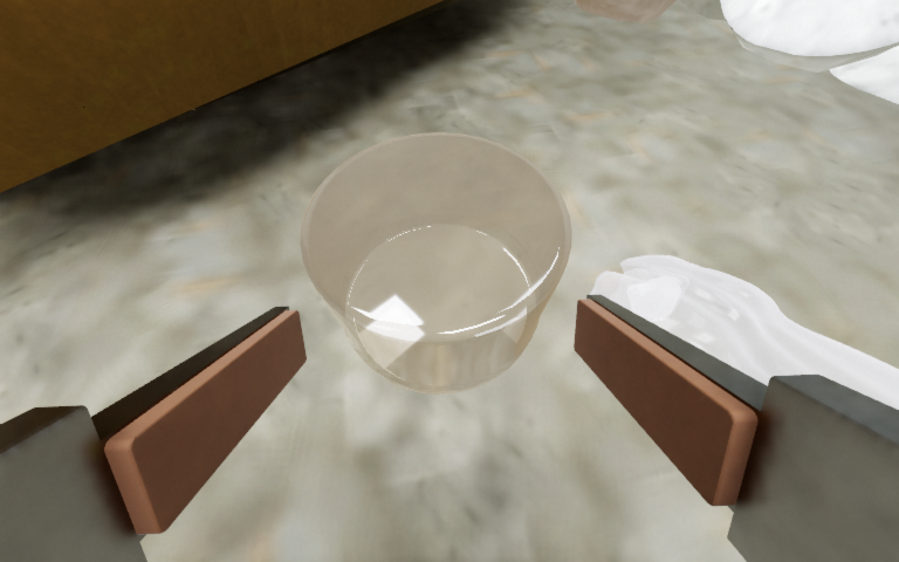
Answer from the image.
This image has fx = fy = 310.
- I'd like to know the width of the clear container @ (447, 272).
1. 0.170 metres 2. 0.085 metres
- 2. 0.085 metres
